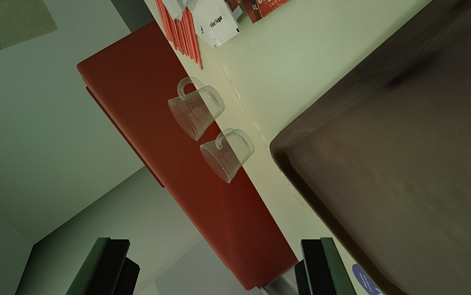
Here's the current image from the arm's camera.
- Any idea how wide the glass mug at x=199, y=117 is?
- Around 8.2 centimetres across.
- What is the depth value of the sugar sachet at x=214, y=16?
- About 27.0 centimetres from the camera.
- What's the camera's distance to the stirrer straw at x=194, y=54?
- About 44.4 centimetres from the camera.
